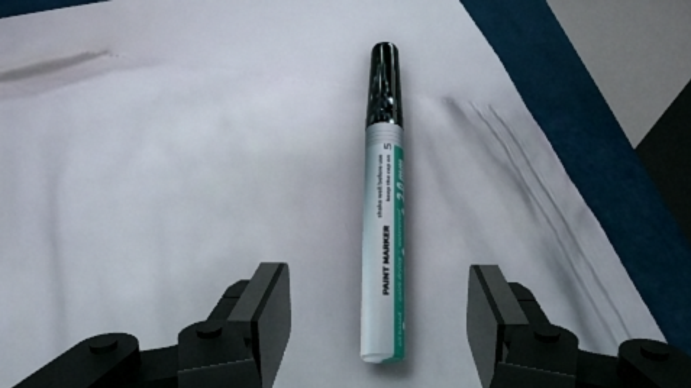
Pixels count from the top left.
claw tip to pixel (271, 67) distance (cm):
16.0
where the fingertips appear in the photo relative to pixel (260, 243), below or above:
below
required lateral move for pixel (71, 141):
left
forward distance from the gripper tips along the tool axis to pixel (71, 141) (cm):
11.5
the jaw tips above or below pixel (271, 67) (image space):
below
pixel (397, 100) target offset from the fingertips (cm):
0.7 right, 4.2 up and 11.3 forward
